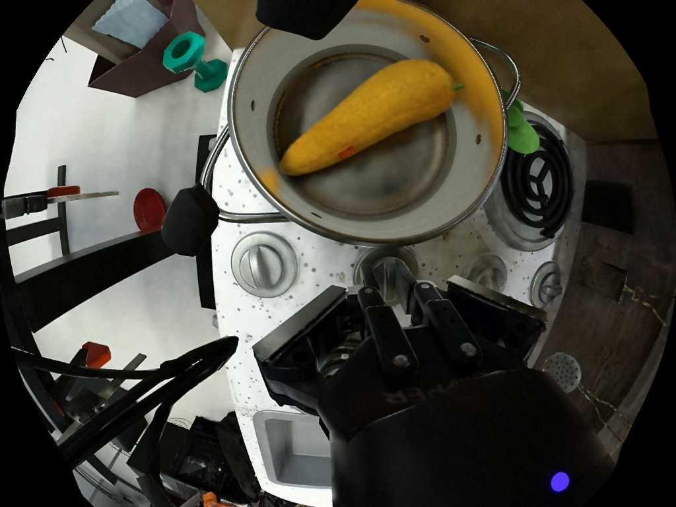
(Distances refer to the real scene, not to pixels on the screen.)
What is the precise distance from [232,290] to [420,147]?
18.1 cm

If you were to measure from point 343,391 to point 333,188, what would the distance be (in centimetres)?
11.7

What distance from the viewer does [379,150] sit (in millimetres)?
144

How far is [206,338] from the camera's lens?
2.768 ft

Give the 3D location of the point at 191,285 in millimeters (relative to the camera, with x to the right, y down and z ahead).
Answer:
(-547, 119, 784)

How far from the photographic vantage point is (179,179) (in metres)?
0.687

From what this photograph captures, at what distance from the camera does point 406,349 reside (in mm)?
77

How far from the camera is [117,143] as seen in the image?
626mm

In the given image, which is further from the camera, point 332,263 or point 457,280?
point 332,263

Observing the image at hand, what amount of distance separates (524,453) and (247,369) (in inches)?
9.34

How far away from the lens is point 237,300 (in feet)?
0.623

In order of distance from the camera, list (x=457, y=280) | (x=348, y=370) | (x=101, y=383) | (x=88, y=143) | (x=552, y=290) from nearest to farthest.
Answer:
(x=348, y=370) < (x=457, y=280) < (x=552, y=290) < (x=88, y=143) < (x=101, y=383)

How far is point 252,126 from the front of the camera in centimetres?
10.3

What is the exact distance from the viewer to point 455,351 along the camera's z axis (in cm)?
7.4

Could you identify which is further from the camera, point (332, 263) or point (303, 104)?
point (332, 263)

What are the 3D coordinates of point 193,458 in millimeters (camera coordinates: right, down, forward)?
(-709, 1008, 734)

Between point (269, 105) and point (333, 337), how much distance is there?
137mm
